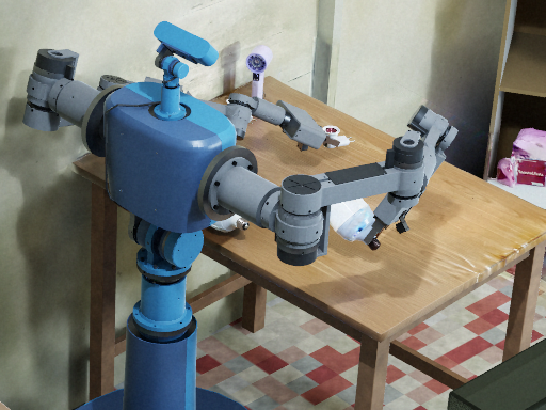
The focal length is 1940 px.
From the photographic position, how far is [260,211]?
4.00 m

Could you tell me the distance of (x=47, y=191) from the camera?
4.76 m

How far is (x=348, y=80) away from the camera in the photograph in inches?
217.63

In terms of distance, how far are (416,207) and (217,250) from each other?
51.9 centimetres

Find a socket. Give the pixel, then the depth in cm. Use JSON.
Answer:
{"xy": [333, 132], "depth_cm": 478.2}

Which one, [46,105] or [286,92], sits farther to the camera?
[286,92]

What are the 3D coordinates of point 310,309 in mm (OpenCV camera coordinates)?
(86, 237, 4433)

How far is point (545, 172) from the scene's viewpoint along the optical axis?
18.992 feet

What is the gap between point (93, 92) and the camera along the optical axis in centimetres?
430.9

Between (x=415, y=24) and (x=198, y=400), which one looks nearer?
(x=198, y=400)

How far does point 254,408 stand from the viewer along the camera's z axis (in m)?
5.25

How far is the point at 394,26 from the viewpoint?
18.340 ft

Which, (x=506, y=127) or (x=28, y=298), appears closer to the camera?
(x=28, y=298)

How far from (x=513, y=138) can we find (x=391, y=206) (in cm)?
193.6

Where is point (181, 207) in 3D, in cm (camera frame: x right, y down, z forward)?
(-19.3, 0.6, 411.9)

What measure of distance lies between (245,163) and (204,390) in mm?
940

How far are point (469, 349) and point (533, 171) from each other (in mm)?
612

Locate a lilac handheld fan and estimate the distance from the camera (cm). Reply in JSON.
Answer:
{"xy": [253, 59], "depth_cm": 500.4}

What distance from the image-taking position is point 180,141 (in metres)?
4.04
